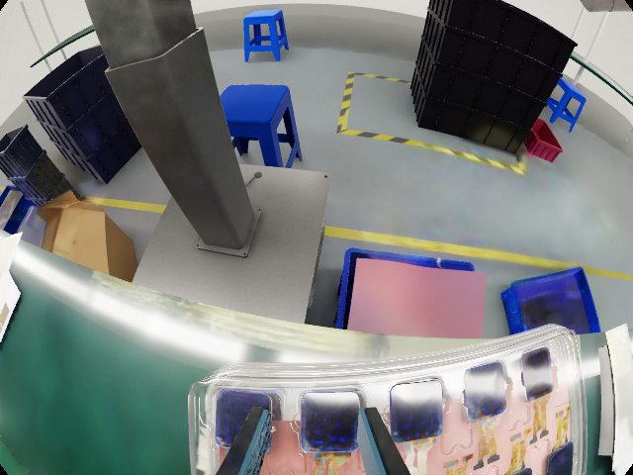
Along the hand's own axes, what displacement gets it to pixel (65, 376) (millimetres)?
left: 282; down: 55; forward: 74
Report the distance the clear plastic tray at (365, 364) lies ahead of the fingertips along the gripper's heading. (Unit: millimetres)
44
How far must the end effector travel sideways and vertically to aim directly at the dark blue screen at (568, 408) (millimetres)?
right: 199; down: 40
